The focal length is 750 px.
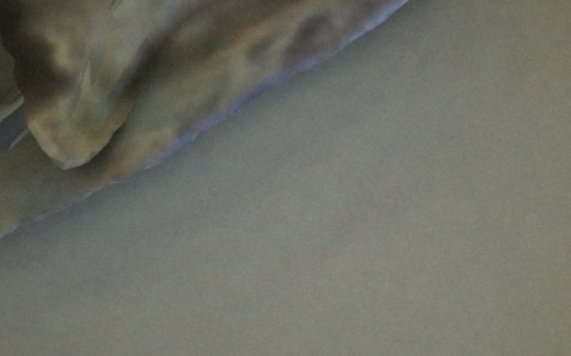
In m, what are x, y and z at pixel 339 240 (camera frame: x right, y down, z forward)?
(0.024, 0.028, 0.331)

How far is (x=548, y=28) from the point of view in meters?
0.330

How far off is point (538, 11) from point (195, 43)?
15.0 cm

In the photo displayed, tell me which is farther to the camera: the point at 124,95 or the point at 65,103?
the point at 124,95

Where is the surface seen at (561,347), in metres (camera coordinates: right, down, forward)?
(0.120, 0.074, 0.318)

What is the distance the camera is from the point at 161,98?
0.296 m

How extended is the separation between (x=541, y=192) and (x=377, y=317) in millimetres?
90

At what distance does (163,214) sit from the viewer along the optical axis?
34.0 centimetres

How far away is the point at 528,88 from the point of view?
0.329 meters

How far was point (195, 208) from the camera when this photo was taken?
1.111 ft

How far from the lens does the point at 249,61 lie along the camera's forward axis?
28.8cm

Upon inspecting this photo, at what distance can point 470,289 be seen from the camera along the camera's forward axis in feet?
1.063

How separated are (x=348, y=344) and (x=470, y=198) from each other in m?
0.084

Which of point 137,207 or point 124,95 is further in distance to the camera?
point 137,207

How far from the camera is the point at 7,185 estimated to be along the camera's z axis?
0.306 m

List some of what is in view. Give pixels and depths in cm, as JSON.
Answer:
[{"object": "cloth", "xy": [204, 75], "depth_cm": 29.3}]

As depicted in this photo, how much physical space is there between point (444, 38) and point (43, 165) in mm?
178
